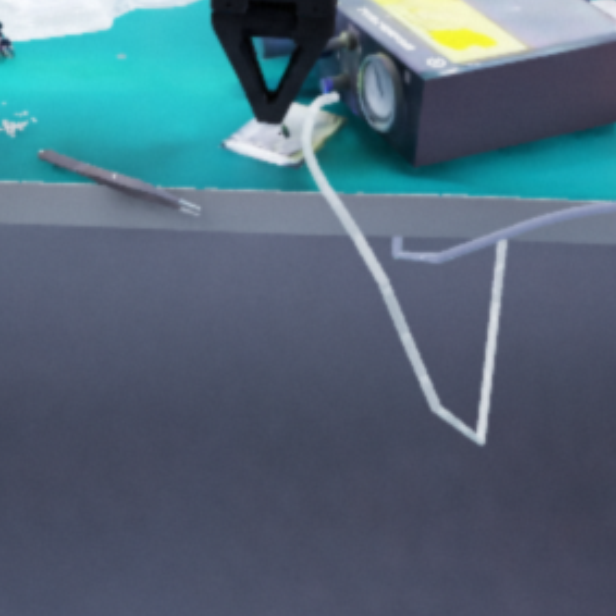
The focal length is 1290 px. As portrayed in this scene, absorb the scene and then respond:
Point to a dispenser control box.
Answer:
(486,40)

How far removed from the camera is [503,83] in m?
0.761

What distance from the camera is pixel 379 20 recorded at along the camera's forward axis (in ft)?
2.594

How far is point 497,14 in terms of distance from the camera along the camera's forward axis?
31.65 inches

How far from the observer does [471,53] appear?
2.486 feet

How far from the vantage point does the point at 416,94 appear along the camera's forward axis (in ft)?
2.439
